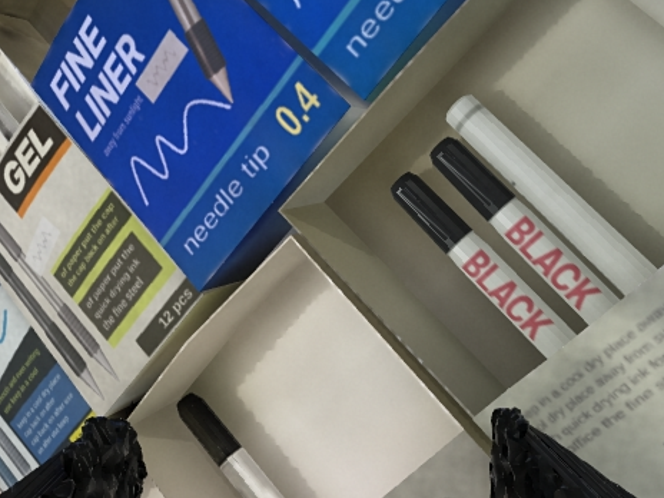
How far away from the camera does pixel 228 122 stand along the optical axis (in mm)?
181

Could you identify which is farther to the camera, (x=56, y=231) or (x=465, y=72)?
(x=56, y=231)

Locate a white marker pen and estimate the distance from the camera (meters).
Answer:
(540, 318), 0.166 meters

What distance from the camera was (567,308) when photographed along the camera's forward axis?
174mm

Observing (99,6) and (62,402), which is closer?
(99,6)

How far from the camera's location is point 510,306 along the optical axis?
0.17 metres

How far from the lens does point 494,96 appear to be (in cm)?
17.5

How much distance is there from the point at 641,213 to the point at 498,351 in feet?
0.18

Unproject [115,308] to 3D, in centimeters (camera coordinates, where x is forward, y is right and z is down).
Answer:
(21.0, -7.4, 2.0)

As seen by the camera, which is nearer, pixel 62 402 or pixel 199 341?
pixel 199 341

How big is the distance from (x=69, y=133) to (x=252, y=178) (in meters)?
0.08

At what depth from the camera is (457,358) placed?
176 millimetres

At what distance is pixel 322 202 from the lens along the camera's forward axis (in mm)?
200

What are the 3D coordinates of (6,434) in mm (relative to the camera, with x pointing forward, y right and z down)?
(245, -129, 74)

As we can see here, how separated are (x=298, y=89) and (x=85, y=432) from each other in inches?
4.59

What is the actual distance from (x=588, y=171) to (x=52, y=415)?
0.20m

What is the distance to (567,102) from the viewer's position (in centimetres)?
16.8

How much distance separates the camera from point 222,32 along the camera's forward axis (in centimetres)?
17.8
